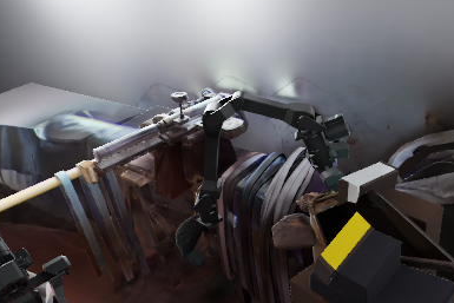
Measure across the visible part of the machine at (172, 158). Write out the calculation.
True span ≈ 35.3 cm
Edges: (146, 120), (192, 186)
Span in the image = √((192 − 146)² + (186 − 120)²) = 80 px
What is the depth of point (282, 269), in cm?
156.4
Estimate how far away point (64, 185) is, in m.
1.766
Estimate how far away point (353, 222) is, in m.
1.000
